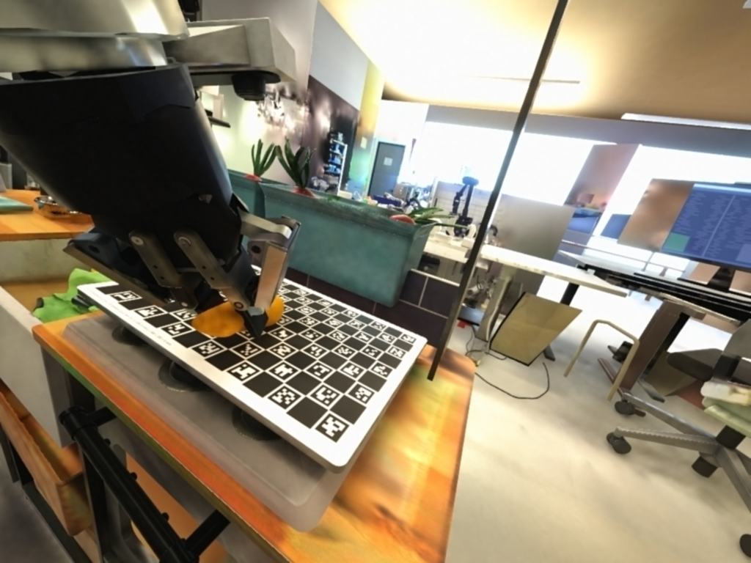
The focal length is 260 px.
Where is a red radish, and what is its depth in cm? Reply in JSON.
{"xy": [293, 163], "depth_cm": 36.8}
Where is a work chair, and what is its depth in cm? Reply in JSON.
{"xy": [728, 374], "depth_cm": 88.4}
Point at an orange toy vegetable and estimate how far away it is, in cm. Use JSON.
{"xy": [218, 325], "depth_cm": 17.7}
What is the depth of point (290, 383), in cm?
19.6
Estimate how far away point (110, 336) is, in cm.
24.3
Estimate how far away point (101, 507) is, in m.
0.358
